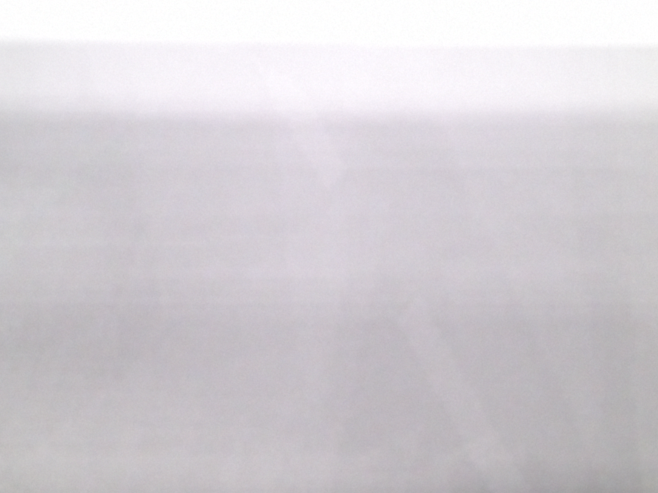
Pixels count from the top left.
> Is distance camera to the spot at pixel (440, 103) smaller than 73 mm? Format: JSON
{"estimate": true}
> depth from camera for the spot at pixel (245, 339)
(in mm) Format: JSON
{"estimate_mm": 30}
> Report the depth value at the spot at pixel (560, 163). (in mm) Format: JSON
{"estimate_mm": 32}
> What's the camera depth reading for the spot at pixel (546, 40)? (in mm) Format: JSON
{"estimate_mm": 34}
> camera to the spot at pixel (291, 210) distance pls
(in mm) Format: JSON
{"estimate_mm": 31}
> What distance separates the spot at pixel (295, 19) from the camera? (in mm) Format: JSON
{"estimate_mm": 34}
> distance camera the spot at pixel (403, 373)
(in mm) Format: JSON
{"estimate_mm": 30}
